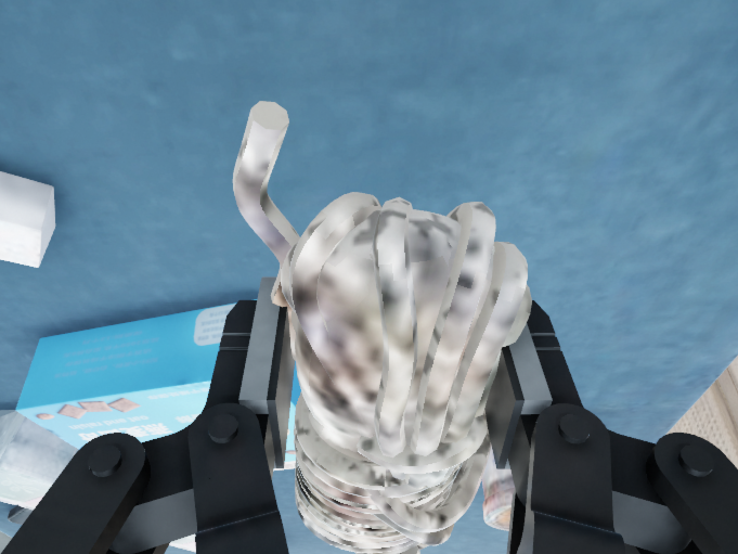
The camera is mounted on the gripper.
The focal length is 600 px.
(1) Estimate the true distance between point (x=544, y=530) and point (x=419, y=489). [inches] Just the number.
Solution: 2.6
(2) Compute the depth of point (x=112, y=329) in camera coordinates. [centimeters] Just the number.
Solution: 37.2
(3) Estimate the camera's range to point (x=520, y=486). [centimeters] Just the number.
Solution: 11.2
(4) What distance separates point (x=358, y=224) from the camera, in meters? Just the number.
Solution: 0.104
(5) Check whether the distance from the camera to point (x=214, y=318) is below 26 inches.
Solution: yes
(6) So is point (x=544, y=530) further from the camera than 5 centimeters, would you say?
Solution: yes
